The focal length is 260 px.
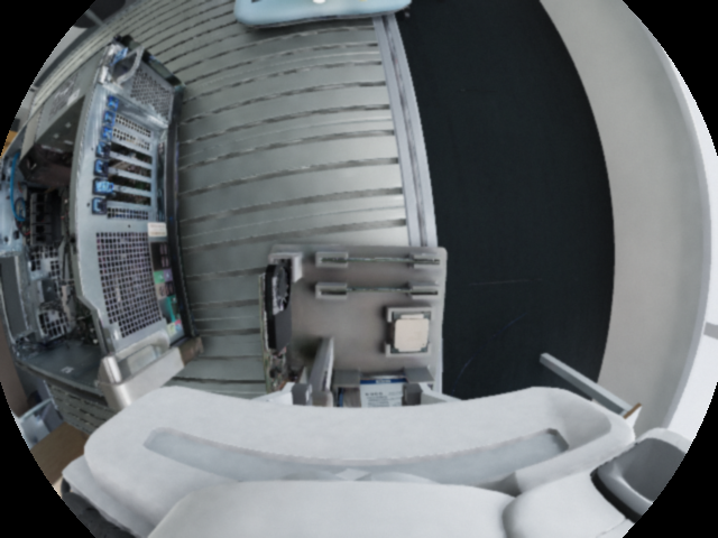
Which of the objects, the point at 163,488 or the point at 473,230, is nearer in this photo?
the point at 163,488

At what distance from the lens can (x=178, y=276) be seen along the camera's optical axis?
292mm

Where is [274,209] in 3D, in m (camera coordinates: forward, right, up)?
(0.307, -0.106, 0.075)

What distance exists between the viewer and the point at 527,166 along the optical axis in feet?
3.704

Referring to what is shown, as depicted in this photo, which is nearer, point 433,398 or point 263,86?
point 433,398

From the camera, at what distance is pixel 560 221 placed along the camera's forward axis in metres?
1.169

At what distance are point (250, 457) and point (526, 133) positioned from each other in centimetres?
165.1

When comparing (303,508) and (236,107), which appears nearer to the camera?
(303,508)

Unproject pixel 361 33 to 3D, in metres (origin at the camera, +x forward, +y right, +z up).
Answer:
(0.280, 0.004, 0.361)

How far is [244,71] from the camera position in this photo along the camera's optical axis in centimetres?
28.1

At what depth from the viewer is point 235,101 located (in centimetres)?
28.7

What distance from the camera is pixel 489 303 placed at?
3.939ft

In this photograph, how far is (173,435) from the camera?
6.2 centimetres

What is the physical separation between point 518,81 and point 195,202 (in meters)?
1.763

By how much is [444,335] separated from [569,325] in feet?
3.011

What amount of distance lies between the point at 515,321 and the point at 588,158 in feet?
4.017

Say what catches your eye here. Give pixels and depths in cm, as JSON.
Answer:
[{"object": "silver processor", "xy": [408, 331], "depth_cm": 30.7}, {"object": "expansion card", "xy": [277, 284], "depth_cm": 25.1}]

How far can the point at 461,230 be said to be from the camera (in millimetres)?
1155
